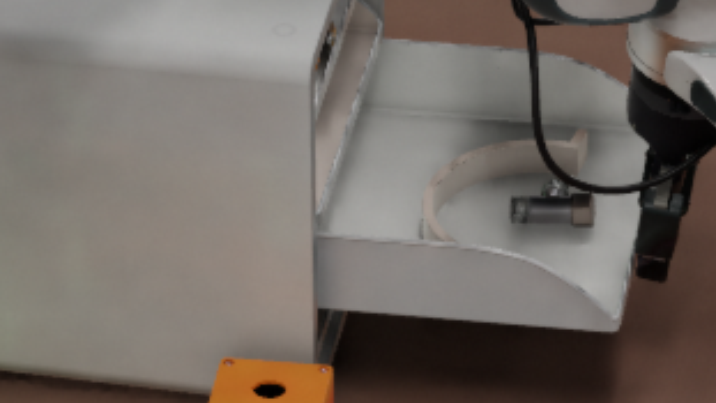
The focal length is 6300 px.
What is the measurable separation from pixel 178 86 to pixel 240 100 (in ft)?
0.141

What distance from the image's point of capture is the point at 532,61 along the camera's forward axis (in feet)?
13.843

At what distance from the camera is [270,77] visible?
422.5cm

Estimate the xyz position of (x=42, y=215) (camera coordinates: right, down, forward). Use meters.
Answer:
(-0.216, 0.010, 4.326)

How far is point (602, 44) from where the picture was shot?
15.809ft

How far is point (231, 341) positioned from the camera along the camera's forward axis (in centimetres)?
435.5

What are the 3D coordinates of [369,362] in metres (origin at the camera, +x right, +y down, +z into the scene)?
(0.008, 0.114, 4.436)

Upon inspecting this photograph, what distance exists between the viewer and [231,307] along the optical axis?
433.8cm

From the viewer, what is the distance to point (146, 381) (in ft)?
14.396

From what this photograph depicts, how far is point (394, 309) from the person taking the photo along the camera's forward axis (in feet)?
14.217

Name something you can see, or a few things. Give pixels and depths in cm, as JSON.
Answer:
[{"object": "silver metal fitting", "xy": [530, 208], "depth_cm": 440.9}, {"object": "white half pipe clamp", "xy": [463, 169], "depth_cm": 445.2}]

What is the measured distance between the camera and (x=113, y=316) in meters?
4.362
